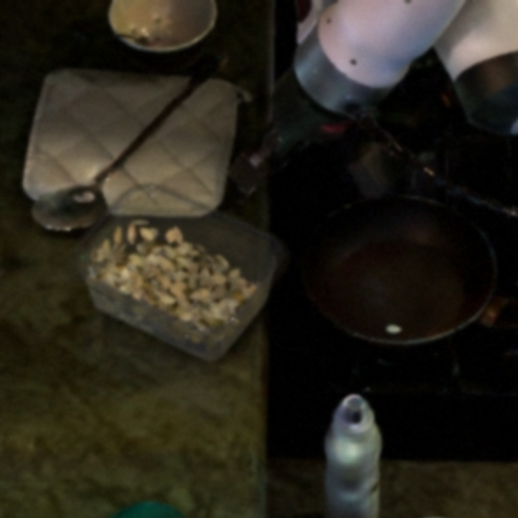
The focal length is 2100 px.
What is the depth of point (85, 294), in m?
2.057
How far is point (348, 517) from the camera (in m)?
2.014
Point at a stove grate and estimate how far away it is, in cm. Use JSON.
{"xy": [302, 378], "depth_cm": 215.6}
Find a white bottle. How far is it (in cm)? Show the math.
Position in the image: (345, 517)
Opposite edges: (325, 478), (378, 478)
Size in the image = 378 - 325 = 53 px
True size ≈ 5.0 cm
Distance from the camera = focal length × true size / size in the image = 2100 × 5.0 / 53 = 198.1 cm
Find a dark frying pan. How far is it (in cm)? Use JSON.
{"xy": [395, 243], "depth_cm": 222.2}
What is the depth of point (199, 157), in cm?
215.0
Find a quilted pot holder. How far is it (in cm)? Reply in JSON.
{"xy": [71, 107], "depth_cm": 220.6}
